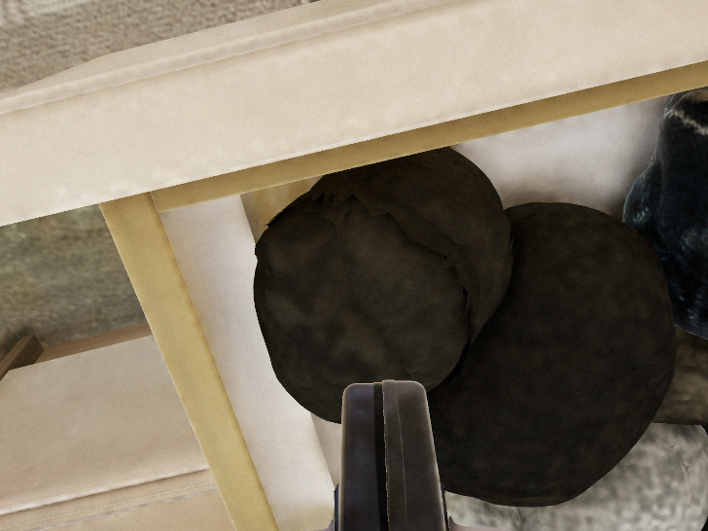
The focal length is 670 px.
deeper object, point (500,53) vs point (628,100)	point (628,100)
more distant of point (222,67) / point (206,207)	point (206,207)
closer to camera (point (123,429) vs point (493,268))	point (493,268)
camera-to-point (175,464) distance	56.4 cm
Distance (point (222,67), point (123,429))	58.4 cm
est. distance point (206,207) to point (493,268)	8.6 cm
distance between point (500,53) and point (175,464)	52.3 cm
